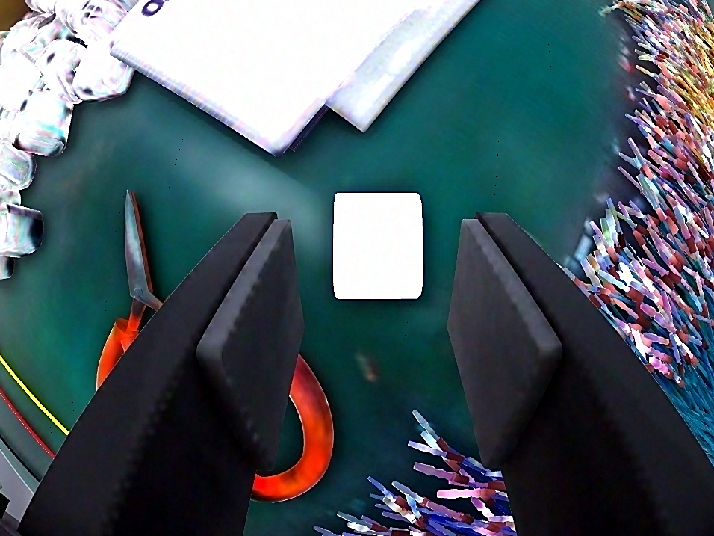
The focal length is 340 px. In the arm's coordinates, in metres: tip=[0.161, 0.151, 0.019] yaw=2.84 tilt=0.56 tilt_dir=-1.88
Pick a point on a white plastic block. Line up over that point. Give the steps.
White plastic block: pixel (361, 238)
Going straight down, the gripper lands at: (375, 278)
Gap right in the image ≈ -0.003 m
Gap up in the image ≈ 0.011 m
Image right, in the arm's axes = (cos(yaw), sin(yaw)) = (cos(2.84), sin(2.84)) = (-0.955, 0.297)
Image up, in the arm's axes = (-sin(yaw), cos(yaw)) = (-0.297, -0.955)
Move = gap right * image right + gap up * image up = -0.003 * (-0.955, 0.297) + 0.011 * (-0.297, -0.955) = (0.000, -0.011) m
Target = tip + move = (0.161, 0.151) + (0.000, -0.011) = (0.161, 0.140) m
Distance to move = sqrt(0.000^2 + (-0.011)^2) = 0.011 m
Lined up to begin with (within 0.02 m)? 0.011 < 0.02, so yes
